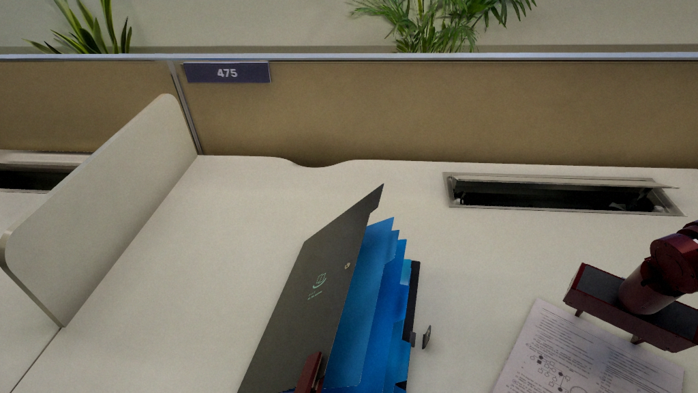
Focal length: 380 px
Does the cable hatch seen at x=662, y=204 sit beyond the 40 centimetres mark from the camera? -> Yes.
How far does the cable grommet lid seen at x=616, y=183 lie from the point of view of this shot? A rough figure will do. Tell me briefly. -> 84 centimetres, roughly.
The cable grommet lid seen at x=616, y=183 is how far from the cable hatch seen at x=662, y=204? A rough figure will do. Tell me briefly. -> 11 centimetres
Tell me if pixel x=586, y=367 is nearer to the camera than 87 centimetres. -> Yes.
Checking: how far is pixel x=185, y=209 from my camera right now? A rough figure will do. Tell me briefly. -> Somewhere near 90 centimetres.
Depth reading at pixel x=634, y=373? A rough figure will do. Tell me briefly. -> Approximately 55 centimetres.
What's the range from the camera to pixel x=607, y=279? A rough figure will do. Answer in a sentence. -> Its depth is about 51 centimetres.
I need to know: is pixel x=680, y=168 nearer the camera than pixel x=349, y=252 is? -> No.
